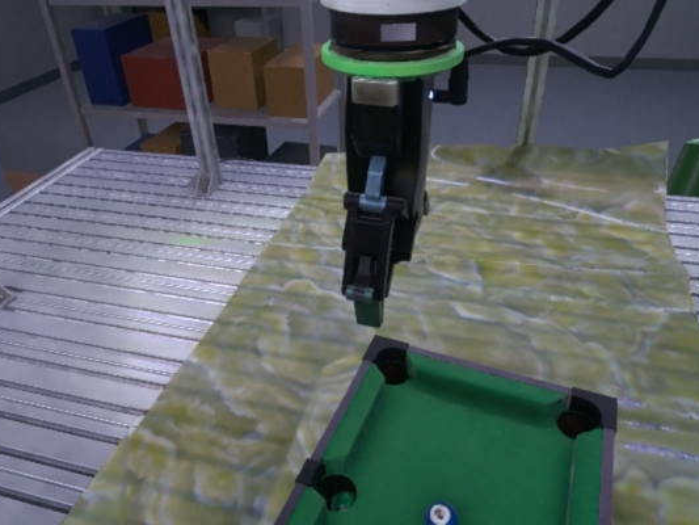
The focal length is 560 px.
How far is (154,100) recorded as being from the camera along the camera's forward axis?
216.3 centimetres

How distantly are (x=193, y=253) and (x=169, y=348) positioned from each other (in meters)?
0.217

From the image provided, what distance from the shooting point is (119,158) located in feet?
3.920

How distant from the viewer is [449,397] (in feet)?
1.805

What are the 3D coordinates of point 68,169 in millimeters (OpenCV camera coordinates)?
(-587, -193, 1150)

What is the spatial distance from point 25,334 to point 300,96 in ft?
4.785

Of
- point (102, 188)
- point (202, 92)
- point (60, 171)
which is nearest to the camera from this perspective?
point (202, 92)

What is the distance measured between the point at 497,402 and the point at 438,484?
0.361 ft

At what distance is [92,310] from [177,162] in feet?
1.632

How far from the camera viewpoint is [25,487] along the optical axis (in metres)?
0.531

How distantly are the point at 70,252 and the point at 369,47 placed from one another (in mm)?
728

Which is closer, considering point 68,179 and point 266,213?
point 266,213

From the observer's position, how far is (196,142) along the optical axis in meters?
1.008

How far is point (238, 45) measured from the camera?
82.76 inches

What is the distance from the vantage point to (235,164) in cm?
115.0

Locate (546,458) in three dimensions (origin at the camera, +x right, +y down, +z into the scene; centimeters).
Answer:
(16.9, 16.9, 49.1)

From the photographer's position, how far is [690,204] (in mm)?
967

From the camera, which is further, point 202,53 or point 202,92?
point 202,53

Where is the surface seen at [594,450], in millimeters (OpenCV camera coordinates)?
(204, 157, 477)

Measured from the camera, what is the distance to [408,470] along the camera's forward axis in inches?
18.98

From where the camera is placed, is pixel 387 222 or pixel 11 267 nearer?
pixel 387 222

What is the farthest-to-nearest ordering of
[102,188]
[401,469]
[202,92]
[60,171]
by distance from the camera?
1. [60,171]
2. [102,188]
3. [202,92]
4. [401,469]

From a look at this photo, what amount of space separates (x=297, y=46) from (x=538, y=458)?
2002 mm
